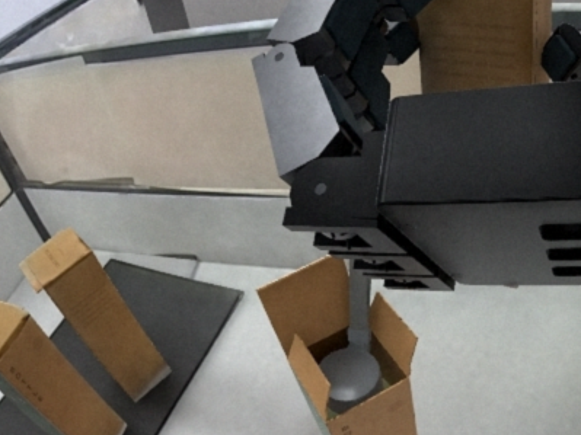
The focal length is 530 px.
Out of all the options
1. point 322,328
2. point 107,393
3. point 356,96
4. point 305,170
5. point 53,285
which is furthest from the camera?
point 107,393

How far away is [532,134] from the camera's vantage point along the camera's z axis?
12.1cm

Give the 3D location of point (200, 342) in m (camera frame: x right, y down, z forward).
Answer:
(-0.117, 0.161, 0.658)

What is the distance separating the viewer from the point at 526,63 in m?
0.232

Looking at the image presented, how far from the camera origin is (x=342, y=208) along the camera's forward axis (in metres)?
0.151

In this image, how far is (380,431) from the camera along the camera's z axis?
36.1 cm

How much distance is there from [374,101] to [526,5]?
0.087 meters

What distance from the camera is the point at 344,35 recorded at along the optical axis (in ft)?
0.622

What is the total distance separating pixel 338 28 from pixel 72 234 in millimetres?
428

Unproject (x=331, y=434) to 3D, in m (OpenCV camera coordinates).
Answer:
(0.024, 0.147, 0.334)

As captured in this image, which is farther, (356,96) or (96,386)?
(96,386)

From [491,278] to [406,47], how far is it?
13.0cm

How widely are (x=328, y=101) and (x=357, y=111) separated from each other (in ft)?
0.217

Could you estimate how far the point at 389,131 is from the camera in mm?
144

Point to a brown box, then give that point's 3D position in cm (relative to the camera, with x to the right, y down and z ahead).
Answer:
(85, 285), at (-20.7, 7.2, 50.2)

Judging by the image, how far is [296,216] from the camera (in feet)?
0.517

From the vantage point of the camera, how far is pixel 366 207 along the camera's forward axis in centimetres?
14.7

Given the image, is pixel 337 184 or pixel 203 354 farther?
pixel 203 354
